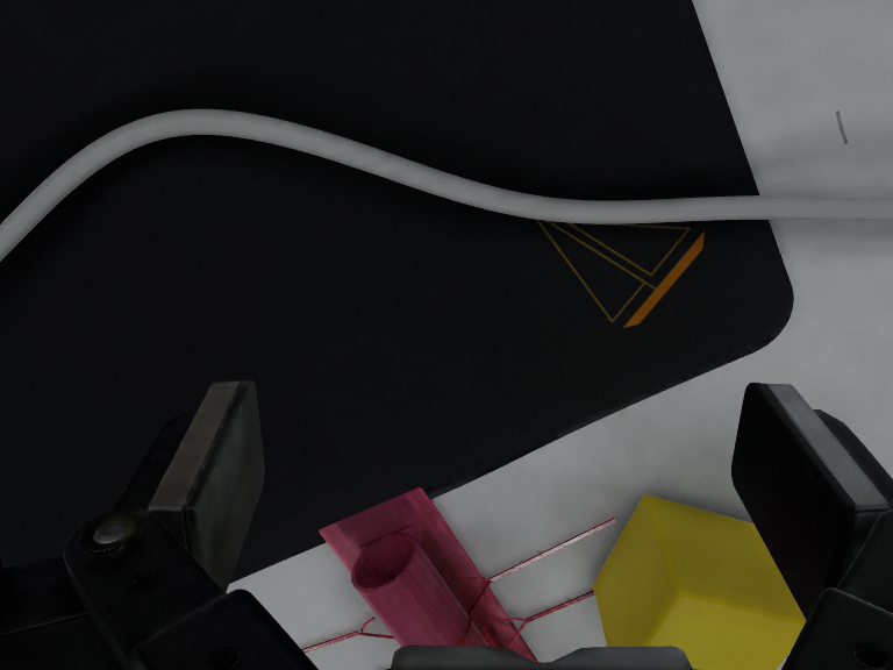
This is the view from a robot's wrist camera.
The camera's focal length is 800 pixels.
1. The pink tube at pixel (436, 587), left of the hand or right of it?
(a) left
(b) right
(a)
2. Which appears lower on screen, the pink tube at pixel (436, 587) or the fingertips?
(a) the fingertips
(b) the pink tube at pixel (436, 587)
(b)
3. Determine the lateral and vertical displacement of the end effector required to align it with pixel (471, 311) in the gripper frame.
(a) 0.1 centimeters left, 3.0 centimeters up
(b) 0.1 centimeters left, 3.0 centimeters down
(b)
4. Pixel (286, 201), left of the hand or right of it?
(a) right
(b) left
(b)
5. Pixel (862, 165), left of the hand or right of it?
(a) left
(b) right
(b)
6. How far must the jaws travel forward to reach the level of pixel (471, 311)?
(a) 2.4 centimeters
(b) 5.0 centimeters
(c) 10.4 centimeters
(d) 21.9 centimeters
(c)
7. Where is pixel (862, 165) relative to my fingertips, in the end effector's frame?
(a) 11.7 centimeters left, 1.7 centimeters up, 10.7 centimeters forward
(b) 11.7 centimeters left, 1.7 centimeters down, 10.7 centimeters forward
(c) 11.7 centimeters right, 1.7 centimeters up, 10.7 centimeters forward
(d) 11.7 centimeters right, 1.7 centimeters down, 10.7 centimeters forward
(c)
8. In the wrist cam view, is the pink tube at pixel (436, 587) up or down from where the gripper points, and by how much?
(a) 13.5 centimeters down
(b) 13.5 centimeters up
(a)
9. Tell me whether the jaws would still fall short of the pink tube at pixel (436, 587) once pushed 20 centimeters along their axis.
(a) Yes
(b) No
(b)
